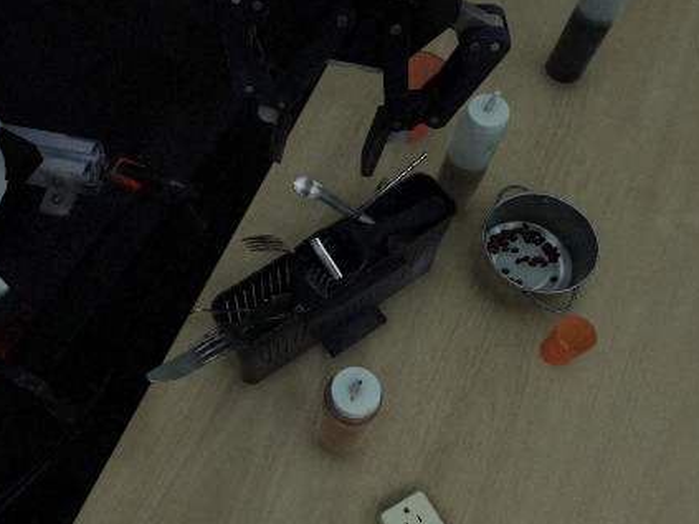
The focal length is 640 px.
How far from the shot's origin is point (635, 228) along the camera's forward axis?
797 millimetres

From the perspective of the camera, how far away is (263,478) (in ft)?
2.011

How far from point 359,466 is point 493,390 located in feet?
0.537

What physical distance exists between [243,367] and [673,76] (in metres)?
0.677

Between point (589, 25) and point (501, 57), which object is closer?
point (501, 57)

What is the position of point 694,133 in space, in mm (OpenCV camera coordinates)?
(414, -150, 871)

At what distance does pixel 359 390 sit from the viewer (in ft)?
1.650

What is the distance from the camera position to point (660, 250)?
30.96 inches

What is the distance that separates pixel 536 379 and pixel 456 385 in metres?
0.084

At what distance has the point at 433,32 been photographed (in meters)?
0.322

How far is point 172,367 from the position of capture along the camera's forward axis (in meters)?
0.482

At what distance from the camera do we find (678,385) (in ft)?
2.328

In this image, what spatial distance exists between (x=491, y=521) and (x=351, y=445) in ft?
0.528

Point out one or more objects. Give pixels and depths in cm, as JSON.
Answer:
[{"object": "brown sauce bottle", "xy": [339, 443], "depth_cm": 58.0}, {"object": "small orange cup", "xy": [557, 342], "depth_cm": 66.5}, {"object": "black utensil", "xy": [374, 232], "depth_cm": 61.3}, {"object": "metal pot", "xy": [554, 212], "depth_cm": 75.4}]

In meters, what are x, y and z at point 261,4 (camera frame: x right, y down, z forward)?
(-0.041, -0.114, 0.303)

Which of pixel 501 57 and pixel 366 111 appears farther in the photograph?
pixel 366 111

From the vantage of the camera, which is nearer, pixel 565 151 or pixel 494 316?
pixel 494 316

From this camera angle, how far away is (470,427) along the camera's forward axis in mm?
662
